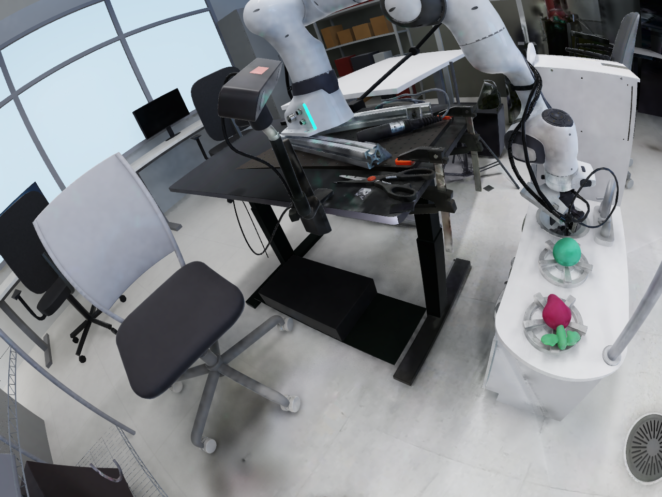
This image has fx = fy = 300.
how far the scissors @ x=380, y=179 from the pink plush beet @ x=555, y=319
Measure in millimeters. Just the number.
419
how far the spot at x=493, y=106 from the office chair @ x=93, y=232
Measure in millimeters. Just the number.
2326
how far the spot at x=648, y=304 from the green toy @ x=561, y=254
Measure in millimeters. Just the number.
267
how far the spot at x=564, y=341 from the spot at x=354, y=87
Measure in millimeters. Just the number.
1330
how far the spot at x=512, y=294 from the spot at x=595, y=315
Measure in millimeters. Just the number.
197
